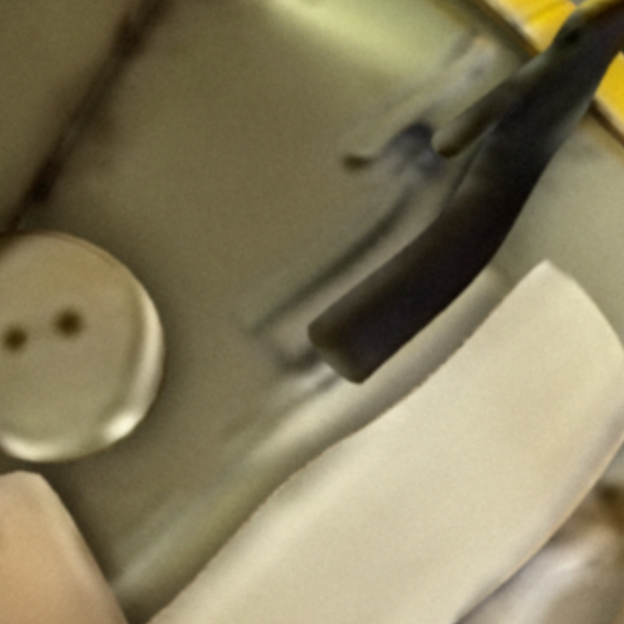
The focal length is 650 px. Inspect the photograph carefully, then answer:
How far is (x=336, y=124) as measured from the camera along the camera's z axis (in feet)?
0.231

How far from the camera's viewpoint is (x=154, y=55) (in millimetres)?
72

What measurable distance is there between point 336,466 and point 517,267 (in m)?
0.029

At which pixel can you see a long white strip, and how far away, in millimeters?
(434, 475), 52 millimeters

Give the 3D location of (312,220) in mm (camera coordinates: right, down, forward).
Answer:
(0, -9, 67)

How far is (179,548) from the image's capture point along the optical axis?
5.7cm

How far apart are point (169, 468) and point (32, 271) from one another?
0.86 inches

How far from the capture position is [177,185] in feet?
0.222

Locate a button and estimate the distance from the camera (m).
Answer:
(4, 342), 0.056 m

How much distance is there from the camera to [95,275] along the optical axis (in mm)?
58

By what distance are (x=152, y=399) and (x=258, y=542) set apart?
0.016 m

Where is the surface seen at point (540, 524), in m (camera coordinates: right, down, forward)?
(0.018, 0.019, 0.050)

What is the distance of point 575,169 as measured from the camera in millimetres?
69

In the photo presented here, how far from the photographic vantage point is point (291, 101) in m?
0.071

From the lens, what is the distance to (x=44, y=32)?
55 millimetres
